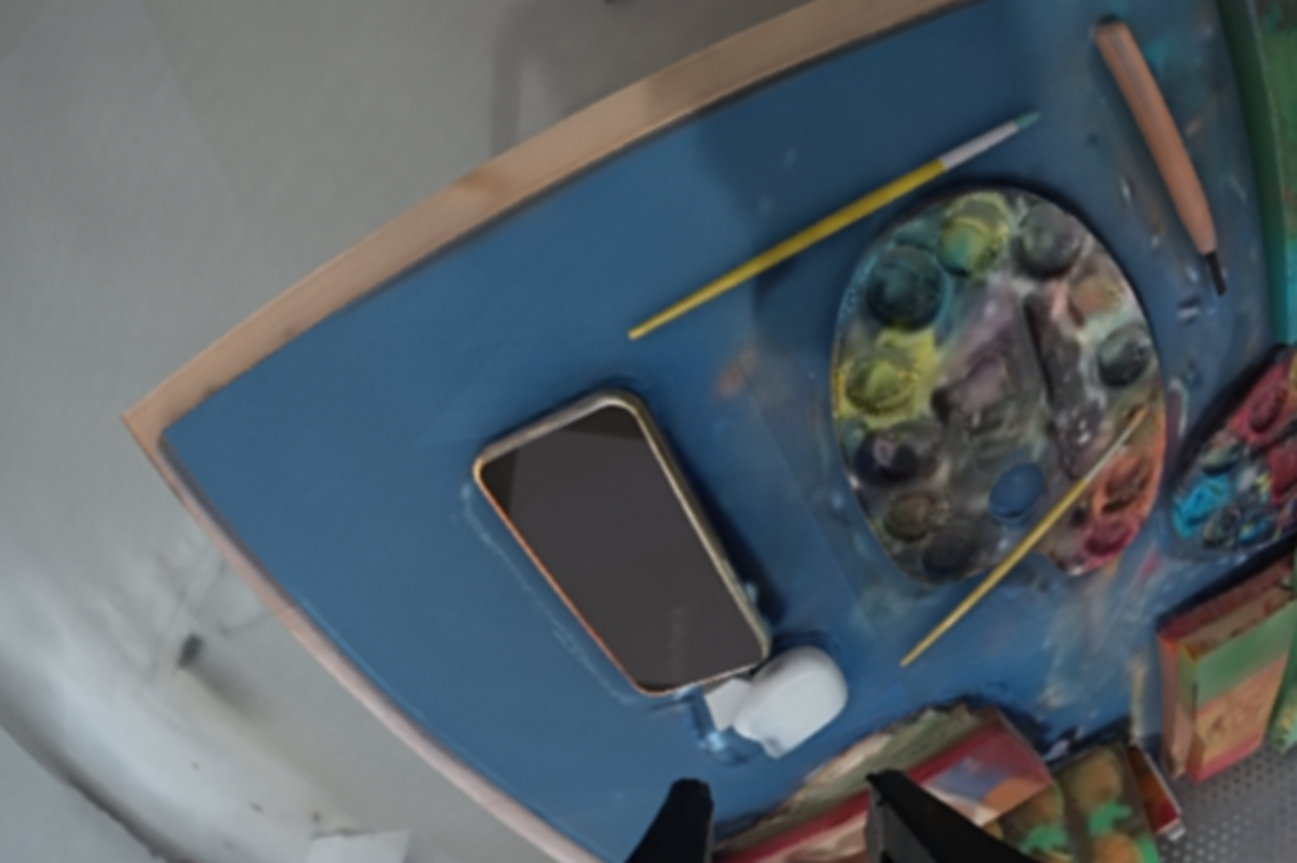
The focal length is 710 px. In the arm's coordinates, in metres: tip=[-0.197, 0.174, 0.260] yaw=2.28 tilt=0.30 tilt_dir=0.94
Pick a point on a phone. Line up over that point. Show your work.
Phone: at (682, 600)
Going straight down, the gripper lands at: (713, 351)
Error right in the picture: about -0.014 m
Error up in the picture: about -0.110 m
Picture right, in the arm's axes = (cos(yaw), sin(yaw)) = (cos(2.28), sin(2.28)) = (-0.651, 0.759)
Picture up, in the arm's axes = (-sin(yaw), cos(yaw)) = (-0.759, -0.651)
Move = error right * picture right + error up * picture up = -0.014 * (-0.651, 0.759) + (-0.110) * (-0.759, -0.651) = (0.093, 0.061) m
New position = tip + move = (-0.197, 0.174) + (0.093, 0.061) = (-0.104, 0.235) m
Length of the move = sqrt(0.093^2 + 0.061^2) = 0.111 m
Already lined up (within 0.02 m)? 0.111 >= 0.02, so no
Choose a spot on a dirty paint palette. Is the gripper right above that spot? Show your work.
Dirty paint palette: at (934, 373)
Going straight down, the gripper lands at: (713, 351)
Error right in the picture: about 0.084 m
Error up in the picture: about -0.008 m
Picture right, in the arm's axes = (cos(yaw), sin(yaw)) = (cos(2.28), sin(2.28)) = (-0.651, 0.759)
Picture up, in the arm's axes = (-sin(yaw), cos(yaw)) = (-0.759, -0.651)
Move = error right * picture right + error up * picture up = 0.084 * (-0.651, 0.759) + (-0.008) * (-0.759, -0.651) = (-0.049, 0.069) m
New position = tip + move = (-0.197, 0.174) + (-0.049, 0.069) = (-0.246, 0.243) m
Length of the move = sqrt((-0.049)^2 + 0.069^2) = 0.085 m
Lined up (within 0.02 m)? 0.085 >= 0.02, so no
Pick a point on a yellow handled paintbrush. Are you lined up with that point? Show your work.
Yellow handled paintbrush: at (975, 146)
Going straight down, the gripper lands at: (713, 351)
Error right in the picture: about 0.093 m
Error up in the picture: about 0.078 m
Picture right, in the arm's axes = (cos(yaw), sin(yaw)) = (cos(2.28), sin(2.28)) = (-0.651, 0.759)
Picture up, in the arm's axes = (-sin(yaw), cos(yaw)) = (-0.759, -0.651)
Move = error right * picture right + error up * picture up = 0.093 * (-0.651, 0.759) + 0.078 * (-0.759, -0.651) = (-0.120, 0.020) m
New position = tip + move = (-0.197, 0.174) + (-0.120, 0.020) = (-0.317, 0.194) m
Length of the move = sqrt((-0.120)^2 + 0.020^2) = 0.122 m
Lined up (within 0.02 m)? 0.122 >= 0.02, so no
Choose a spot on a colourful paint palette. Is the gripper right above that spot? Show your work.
Colourful paint palette: at (1225, 491)
Going straight down, the gripper lands at: (713, 351)
Error right in the picture: about 0.269 m
Error up in the picture: about -0.086 m
Picture right, in the arm's axes = (cos(yaw), sin(yaw)) = (cos(2.28), sin(2.28)) = (-0.651, 0.759)
Picture up, in the arm's axes = (-sin(yaw), cos(yaw)) = (-0.759, -0.651)
Move = error right * picture right + error up * picture up = 0.269 * (-0.651, 0.759) + (-0.086) * (-0.759, -0.651) = (-0.110, 0.260) m
New position = tip + move = (-0.197, 0.174) + (-0.110, 0.260) = (-0.307, 0.434) m
Length of the move = sqrt((-0.110)^2 + 0.260^2) = 0.282 m
Lined up (within 0.02 m)? 0.282 >= 0.02, so no
